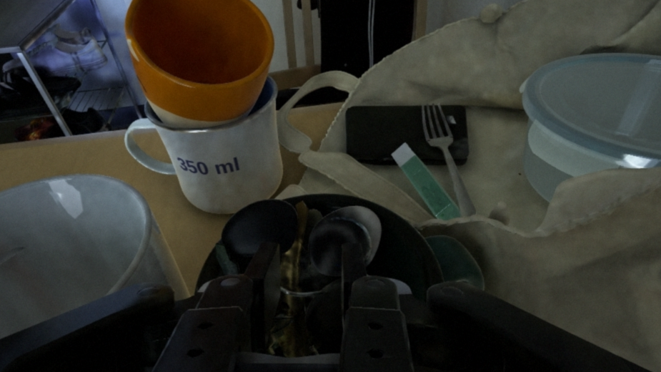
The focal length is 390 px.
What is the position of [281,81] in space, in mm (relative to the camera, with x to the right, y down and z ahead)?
(-129, -274, 1027)

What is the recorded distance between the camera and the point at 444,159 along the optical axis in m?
0.35

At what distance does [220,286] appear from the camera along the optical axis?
0.10 m

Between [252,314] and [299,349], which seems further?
[299,349]

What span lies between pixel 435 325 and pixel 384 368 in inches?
1.46

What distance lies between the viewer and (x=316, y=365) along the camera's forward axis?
0.231 feet

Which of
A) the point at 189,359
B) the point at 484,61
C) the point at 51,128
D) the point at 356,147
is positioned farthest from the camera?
the point at 51,128

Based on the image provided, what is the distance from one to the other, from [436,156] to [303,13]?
76.4 cm

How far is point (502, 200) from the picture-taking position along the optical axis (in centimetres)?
31.9

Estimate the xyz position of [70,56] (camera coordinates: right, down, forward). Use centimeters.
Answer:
(-87.5, -43.4, 132.5)

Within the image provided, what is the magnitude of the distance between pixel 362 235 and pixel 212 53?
0.20 m

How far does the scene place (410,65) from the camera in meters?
0.43

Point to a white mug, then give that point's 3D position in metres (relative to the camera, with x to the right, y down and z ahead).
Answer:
[233, 159], at (-0.071, -0.020, 0.286)

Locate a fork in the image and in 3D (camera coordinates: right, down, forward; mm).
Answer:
(437, 142), at (95, -39, 349)

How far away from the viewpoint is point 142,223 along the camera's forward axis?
0.18 metres

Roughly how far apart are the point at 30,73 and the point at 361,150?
44.68 inches

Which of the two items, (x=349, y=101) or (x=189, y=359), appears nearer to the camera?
(x=189, y=359)

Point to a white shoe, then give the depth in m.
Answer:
[61,55], 1.316 m

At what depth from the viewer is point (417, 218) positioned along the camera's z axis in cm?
28.0

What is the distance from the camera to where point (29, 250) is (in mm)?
181
